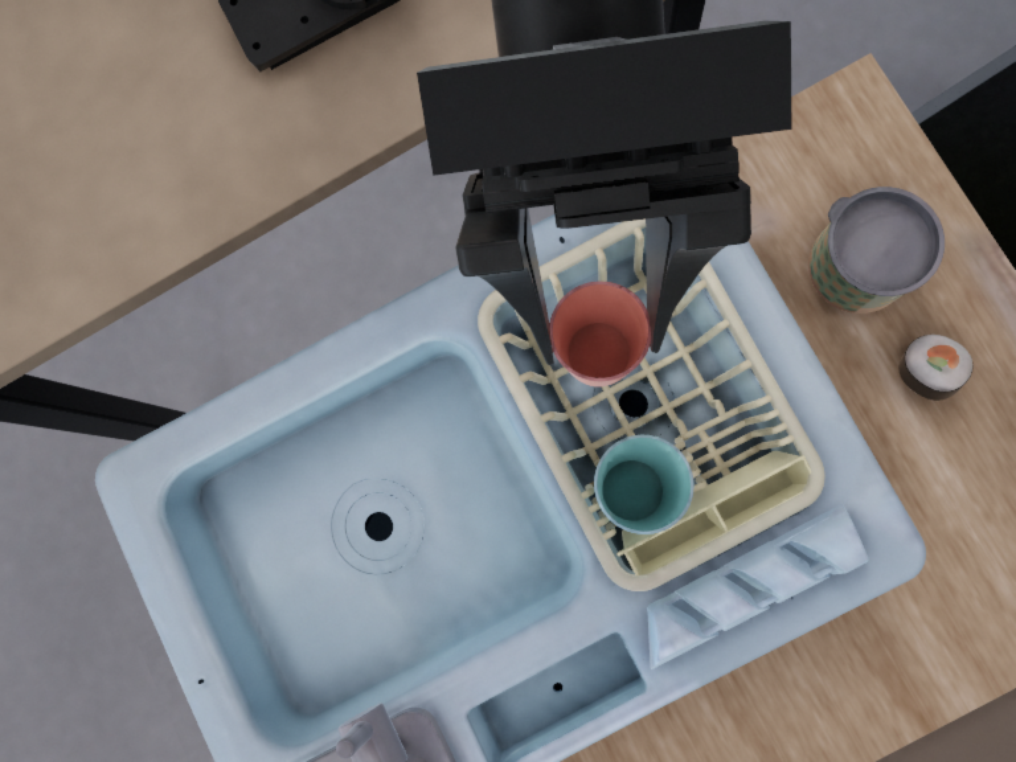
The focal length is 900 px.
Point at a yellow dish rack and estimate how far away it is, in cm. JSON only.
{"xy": [771, 496], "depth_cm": 51.5}
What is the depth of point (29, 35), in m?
0.69
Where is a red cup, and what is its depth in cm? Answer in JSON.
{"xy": [593, 347], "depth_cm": 43.9}
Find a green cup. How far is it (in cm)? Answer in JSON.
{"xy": [651, 498], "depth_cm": 52.2}
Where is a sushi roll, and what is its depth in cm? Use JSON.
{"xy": [945, 375], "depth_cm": 53.4}
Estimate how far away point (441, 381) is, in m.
0.57
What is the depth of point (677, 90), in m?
0.22
